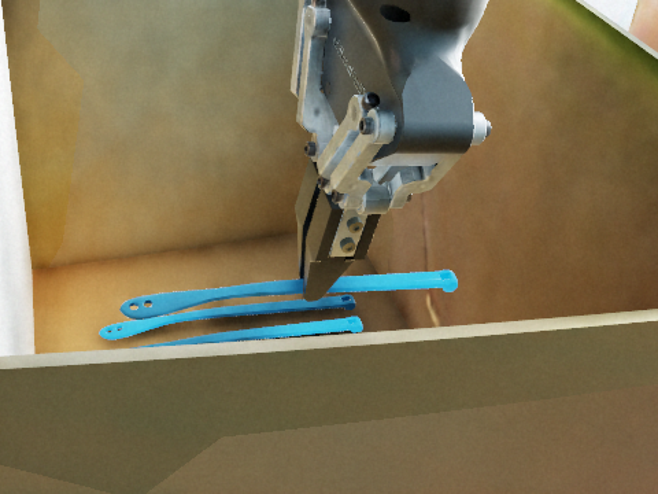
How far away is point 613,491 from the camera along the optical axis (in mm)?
239

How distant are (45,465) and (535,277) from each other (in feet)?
0.827

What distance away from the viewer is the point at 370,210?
317 millimetres

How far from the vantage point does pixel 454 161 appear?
0.300m

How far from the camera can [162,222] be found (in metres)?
0.548

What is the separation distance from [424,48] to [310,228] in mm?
96

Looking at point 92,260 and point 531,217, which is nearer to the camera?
point 531,217

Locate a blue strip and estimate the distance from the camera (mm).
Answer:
(185, 301), 359 mm

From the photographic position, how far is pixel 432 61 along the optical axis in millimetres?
275

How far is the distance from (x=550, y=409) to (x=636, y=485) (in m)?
0.049

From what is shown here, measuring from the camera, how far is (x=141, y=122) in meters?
0.506

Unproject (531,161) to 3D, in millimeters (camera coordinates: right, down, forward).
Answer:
(84, -35, 387)

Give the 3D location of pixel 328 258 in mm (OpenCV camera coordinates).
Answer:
(0, 4, 355)

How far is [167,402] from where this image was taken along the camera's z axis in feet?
0.597

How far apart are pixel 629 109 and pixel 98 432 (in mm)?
223

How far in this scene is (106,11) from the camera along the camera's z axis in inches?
18.30

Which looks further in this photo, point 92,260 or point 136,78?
point 92,260

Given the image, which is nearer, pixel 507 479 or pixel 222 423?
pixel 222 423
